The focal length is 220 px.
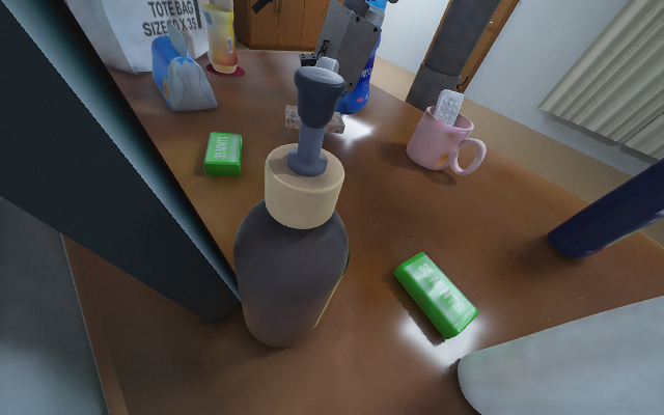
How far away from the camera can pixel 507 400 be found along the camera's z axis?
6.63 inches

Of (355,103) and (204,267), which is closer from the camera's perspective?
(204,267)

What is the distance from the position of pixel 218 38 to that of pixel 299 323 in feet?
2.14

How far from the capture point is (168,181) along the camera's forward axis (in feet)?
0.31

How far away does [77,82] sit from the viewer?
0.06m

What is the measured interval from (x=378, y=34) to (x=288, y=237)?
304 millimetres

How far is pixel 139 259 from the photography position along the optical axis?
4.08 inches

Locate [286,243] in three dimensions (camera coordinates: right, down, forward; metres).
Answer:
(-0.023, 0.018, 0.114)

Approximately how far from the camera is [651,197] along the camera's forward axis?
0.926 ft

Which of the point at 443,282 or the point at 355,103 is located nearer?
the point at 443,282

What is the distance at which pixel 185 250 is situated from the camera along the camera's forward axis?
0.394 ft

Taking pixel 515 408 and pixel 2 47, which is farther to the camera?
pixel 515 408

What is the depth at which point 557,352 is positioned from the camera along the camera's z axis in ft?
0.47

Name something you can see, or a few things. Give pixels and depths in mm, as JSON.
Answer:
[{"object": "blue tissue pack", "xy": [169, 68], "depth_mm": 382}, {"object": "dark blue pump bottle", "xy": [611, 213], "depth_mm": 314}, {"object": "pink mug", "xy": [446, 140], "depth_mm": 424}]

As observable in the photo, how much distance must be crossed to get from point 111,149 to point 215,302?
14.6 centimetres

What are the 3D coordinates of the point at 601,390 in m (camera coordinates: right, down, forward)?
(0.147, 0.100, 0.122)

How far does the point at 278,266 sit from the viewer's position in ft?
0.37

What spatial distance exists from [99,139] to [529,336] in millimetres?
271
